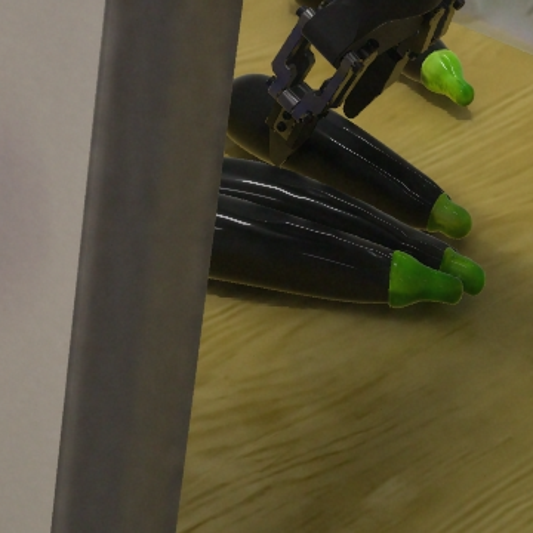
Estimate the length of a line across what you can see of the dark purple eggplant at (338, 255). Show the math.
Physical span ≈ 3.4 cm
Edges: (330, 298), (343, 230)
Span in the image = √((343 − 330)² + (298 − 230)²) = 69 px
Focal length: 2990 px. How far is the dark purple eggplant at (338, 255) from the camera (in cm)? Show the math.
Distance = focal length × physical span ÷ span in the image = 2990 × 3.4 ÷ 69 = 147.3 cm
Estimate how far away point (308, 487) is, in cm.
131.7
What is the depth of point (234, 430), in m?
1.350
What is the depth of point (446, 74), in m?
1.670
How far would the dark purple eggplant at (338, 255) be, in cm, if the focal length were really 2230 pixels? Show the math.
Distance = focal length × physical span ÷ span in the image = 2230 × 3.4 ÷ 69 = 109.9 cm
